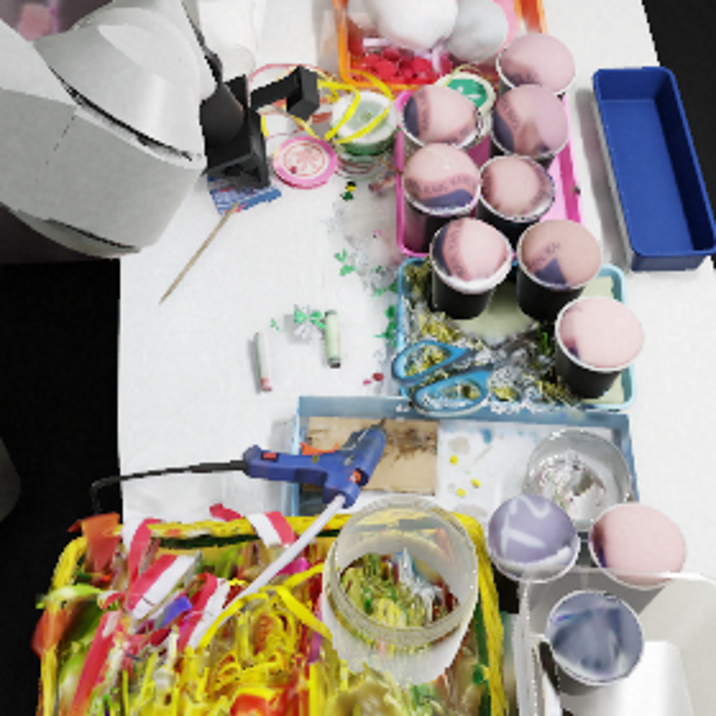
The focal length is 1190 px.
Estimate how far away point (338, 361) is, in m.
1.148
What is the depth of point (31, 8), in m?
1.623
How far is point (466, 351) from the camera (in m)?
1.137
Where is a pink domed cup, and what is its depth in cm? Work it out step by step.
Pixel: (420, 180)
Opposite edges: (404, 198), (478, 198)
Size in the image = 478 - 404 = 74 px
Real size ≈ 7.0 cm
Distance = focal length * real size / size in the image = 1190 * 7.0 / 74 = 112.6 cm
